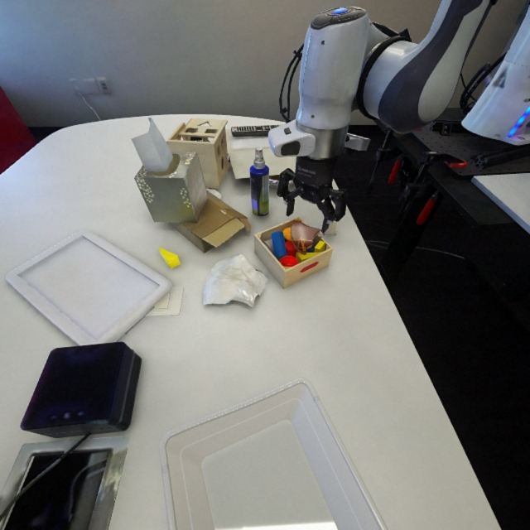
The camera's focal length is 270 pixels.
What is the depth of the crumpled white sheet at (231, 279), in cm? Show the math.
Real size ≈ 13.8 cm
Edge pixels: (207, 278), (267, 281)
Apparent size = √((267 − 207)² + (281 − 278)²) = 60 px
Distance from the camera = focal length × real size / apparent size = 270 × 13.8 / 60 = 62.1 cm
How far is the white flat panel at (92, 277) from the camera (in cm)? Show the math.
Real size ≈ 20.8 cm
Edge pixels: (52, 322), (119, 249)
Apparent size = √((119 − 52)² + (322 − 249)²) = 99 px
Distance from the camera = focal length × real size / apparent size = 270 × 20.8 / 99 = 56.7 cm
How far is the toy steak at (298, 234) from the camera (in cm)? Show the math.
Real size ≈ 5.7 cm
Edge pixels: (290, 231), (313, 242)
Apparent size = √((313 − 290)² + (242 − 231)²) = 25 px
Distance from the camera = focal length × real size / apparent size = 270 × 5.7 / 25 = 61.6 cm
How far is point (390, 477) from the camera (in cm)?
38.7
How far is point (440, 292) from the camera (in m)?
1.527
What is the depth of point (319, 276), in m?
0.630
